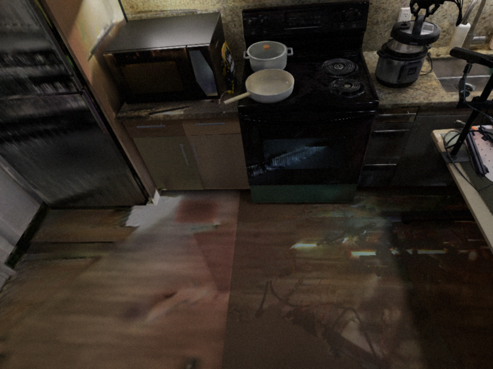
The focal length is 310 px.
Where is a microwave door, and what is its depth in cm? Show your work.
Pixel: (161, 66)
Endpoints: (114, 79), (192, 72)
Span in the image = sqrt((192 - 114)^2 + (79 - 72)^2) = 78 px
Physical span: about 48.0 cm
Distance from the camera = focal length * physical span / span in the image = 310 * 48.0 / 78 = 190.8 cm
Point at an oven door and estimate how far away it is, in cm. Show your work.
Pixel: (296, 151)
Endpoints: (243, 151), (367, 146)
Span in the image = sqrt((367 - 243)^2 + (151 - 146)^2) = 124 px
Physical span: about 75.5 cm
Distance from the camera = focal length * physical span / span in the image = 310 * 75.5 / 124 = 188.8 cm
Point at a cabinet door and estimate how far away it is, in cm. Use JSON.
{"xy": [178, 157], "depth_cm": 218.3}
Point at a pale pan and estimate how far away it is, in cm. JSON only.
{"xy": [280, 85], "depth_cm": 180.1}
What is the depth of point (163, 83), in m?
1.82
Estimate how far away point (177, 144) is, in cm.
208.4
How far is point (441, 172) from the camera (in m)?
1.55
